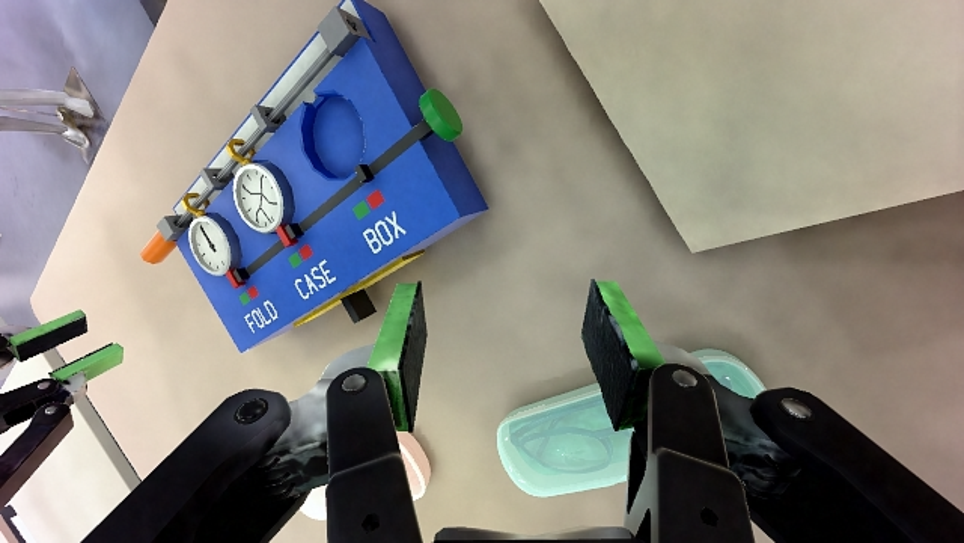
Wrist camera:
wrist cam up-down from the tool axis to point (547, 175)	12 mm up
wrist cam up-down from the tool axis to point (899, 332)	40 mm down
wrist cam up-down from the tool axis to point (826, 23)	80 mm up
end effector lateral offset to point (899, 332)	190 mm right
end effector lateral offset to the cracked dial seen at (256, 202)	161 mm left
point (826, 23) distance from lens	103 mm
fingertip-to-round dial seen at (216, 249) lateral offset	211 mm left
